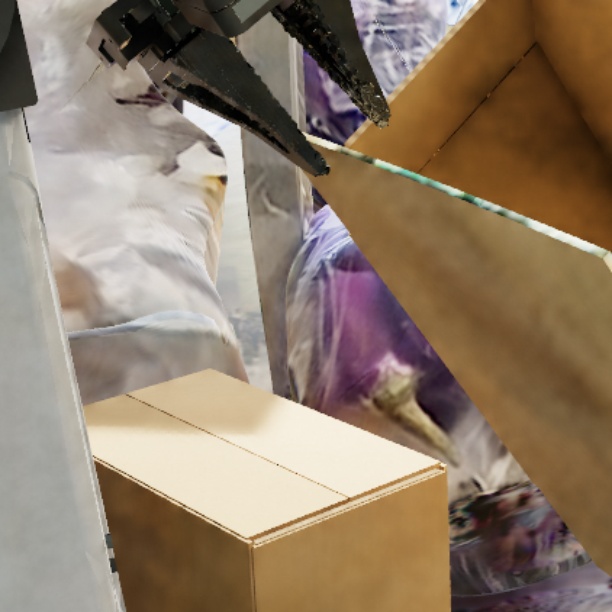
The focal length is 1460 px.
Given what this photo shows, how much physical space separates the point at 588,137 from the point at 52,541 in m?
0.427

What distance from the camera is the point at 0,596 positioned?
42.0 cm

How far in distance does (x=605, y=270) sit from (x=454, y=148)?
10.97 inches

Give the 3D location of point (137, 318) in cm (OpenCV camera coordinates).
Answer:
(-14.5, 1.0, 125.6)

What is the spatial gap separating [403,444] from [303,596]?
29.9 centimetres

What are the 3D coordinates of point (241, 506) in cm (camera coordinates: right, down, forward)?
(-3.7, 11.5, 84.2)

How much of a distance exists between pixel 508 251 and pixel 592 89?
0.241 meters

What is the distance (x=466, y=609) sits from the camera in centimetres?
124.5

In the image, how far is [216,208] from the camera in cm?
141.8

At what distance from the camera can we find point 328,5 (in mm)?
550

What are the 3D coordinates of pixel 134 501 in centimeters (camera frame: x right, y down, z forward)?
(-10.4, 11.8, 89.3)

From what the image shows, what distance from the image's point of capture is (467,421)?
1.089 meters

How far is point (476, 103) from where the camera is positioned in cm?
70.7

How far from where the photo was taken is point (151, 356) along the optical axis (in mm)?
1254

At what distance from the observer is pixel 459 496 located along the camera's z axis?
1.087m

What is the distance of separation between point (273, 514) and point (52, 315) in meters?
0.442

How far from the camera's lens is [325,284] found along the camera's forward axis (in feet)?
3.903

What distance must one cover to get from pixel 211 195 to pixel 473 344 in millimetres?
795
